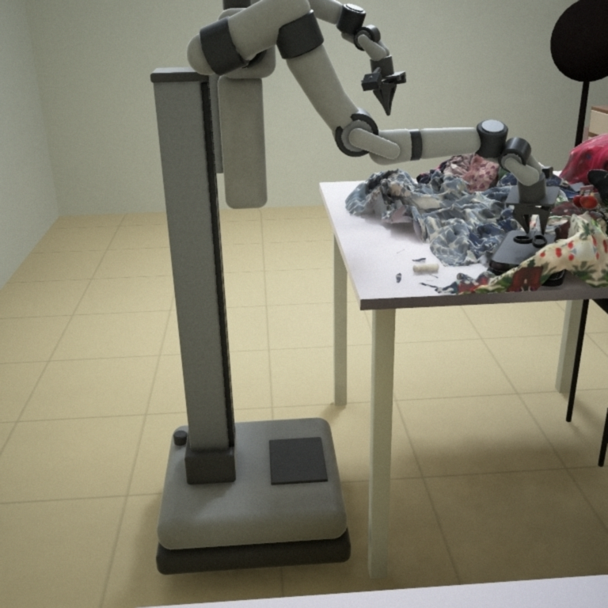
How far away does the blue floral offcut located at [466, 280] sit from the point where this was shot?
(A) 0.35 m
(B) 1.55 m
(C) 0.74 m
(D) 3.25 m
(B) 1.55 m
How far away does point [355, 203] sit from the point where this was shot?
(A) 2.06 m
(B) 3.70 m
(A) 2.06 m
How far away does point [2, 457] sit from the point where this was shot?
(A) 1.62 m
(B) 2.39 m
(B) 2.39 m
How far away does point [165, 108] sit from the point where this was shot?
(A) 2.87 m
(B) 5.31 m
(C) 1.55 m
(C) 1.55 m
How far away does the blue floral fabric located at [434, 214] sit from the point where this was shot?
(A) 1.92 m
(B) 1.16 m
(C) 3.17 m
(A) 1.92 m
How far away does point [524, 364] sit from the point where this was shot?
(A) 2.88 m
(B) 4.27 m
(A) 2.88 m
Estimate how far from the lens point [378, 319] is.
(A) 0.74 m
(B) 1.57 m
(B) 1.57 m
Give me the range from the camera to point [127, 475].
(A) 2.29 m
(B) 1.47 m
(A) 2.29 m
